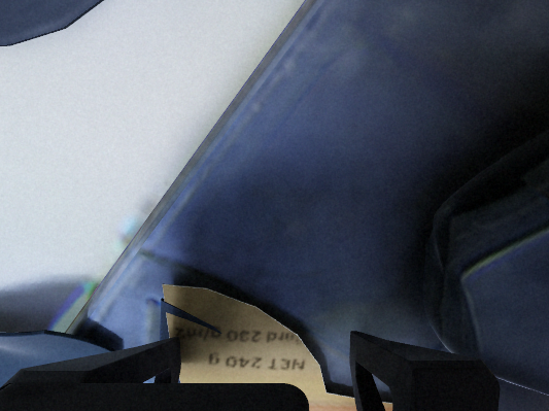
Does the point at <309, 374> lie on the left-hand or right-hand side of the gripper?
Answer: right
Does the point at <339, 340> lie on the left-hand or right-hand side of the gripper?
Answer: right
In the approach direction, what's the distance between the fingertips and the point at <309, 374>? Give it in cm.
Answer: 0.7 centimeters
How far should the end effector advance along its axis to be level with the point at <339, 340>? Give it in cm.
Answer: 1.0 centimeters
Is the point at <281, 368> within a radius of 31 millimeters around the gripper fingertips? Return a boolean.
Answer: true
